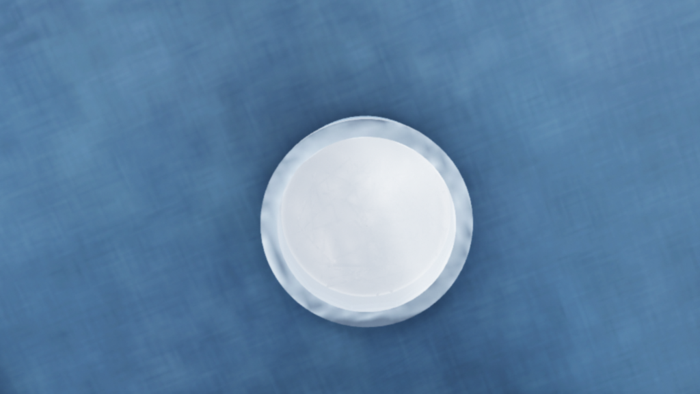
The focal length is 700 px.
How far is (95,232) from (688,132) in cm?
20.3

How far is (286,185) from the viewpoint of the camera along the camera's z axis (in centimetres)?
20.1

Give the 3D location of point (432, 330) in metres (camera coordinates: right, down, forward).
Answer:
(0.029, 0.047, 0.247)

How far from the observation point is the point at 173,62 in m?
0.23

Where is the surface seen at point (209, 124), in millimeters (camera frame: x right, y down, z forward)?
(-47, -24, 236)

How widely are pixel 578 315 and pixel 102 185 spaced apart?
171 mm

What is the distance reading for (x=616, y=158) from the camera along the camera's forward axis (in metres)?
0.24

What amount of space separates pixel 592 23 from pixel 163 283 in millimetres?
169

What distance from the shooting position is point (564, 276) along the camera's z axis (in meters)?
0.24

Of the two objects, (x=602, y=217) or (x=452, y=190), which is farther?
(x=602, y=217)

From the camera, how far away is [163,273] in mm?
245

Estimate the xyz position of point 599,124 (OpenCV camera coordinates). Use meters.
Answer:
(0.083, -0.024, 0.234)

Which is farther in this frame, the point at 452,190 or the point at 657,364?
the point at 657,364

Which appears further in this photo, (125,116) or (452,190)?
(125,116)

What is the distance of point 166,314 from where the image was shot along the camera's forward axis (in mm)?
247

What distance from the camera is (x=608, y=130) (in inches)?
9.23

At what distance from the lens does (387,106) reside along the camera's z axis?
0.23m

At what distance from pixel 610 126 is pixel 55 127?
0.609ft

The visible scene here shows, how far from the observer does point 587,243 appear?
24.1 centimetres

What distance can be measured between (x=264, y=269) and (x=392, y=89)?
0.08 m

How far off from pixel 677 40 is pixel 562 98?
0.134ft
